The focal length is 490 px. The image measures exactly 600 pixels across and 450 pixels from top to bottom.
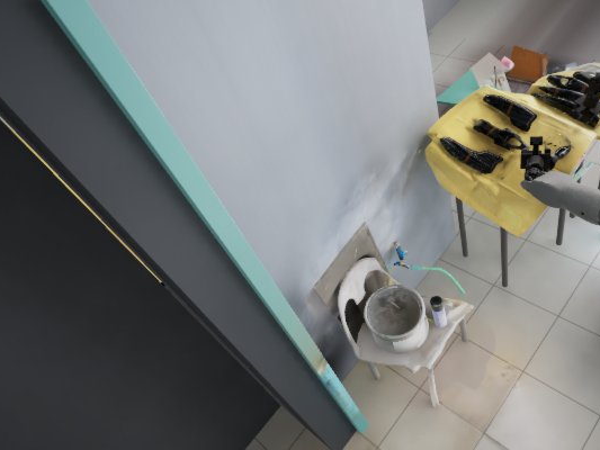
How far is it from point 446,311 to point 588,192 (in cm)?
93.7

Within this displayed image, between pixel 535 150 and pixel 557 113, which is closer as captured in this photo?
pixel 535 150

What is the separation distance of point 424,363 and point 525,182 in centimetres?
90.5

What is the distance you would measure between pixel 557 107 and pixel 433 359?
1307mm

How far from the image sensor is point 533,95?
7.703 ft

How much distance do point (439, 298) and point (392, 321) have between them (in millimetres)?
228

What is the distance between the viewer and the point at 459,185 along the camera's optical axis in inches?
82.37

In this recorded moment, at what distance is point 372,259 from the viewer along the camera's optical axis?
2.244m

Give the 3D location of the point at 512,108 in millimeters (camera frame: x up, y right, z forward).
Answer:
(533, 980, 2217)

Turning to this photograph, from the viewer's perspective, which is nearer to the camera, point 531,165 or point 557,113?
point 531,165

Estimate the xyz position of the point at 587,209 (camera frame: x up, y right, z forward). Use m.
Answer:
(0.047, 0.892, 1.490)

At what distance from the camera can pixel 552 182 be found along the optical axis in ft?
5.306

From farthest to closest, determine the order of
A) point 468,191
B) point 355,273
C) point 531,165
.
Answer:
1. point 355,273
2. point 468,191
3. point 531,165

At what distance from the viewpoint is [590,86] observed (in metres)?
1.917

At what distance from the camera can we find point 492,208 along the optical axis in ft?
6.620

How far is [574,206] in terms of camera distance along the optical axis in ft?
5.028

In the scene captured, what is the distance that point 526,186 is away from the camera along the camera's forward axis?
5.659 feet

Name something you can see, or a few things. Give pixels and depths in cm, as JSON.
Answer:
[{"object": "white plastic chair", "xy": [373, 352], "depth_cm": 225.6}]
